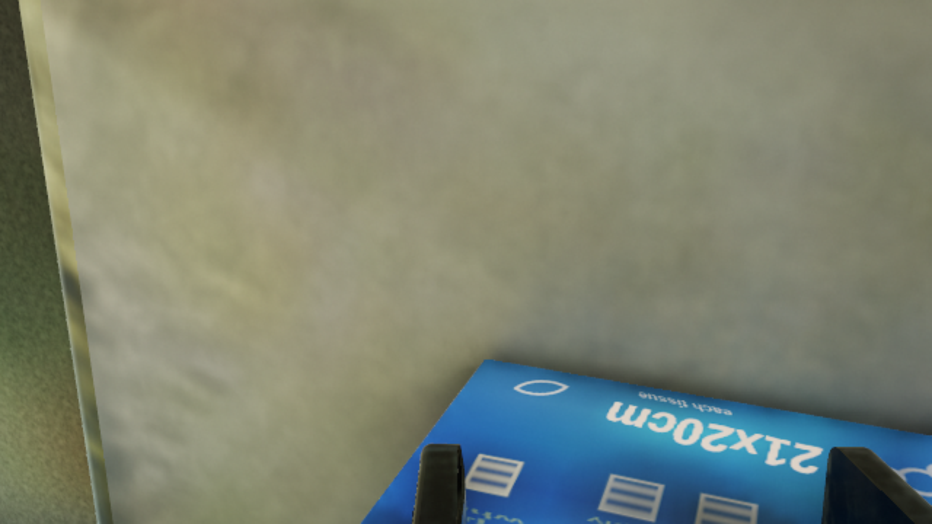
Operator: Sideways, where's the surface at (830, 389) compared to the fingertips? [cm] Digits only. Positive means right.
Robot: 5.1
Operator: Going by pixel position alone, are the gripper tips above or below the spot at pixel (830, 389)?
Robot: below
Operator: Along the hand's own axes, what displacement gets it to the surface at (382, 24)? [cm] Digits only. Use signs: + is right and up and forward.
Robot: -5.3, 8.6, 6.3
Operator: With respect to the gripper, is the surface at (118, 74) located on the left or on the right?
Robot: left
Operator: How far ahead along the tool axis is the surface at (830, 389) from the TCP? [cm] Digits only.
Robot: 3.8
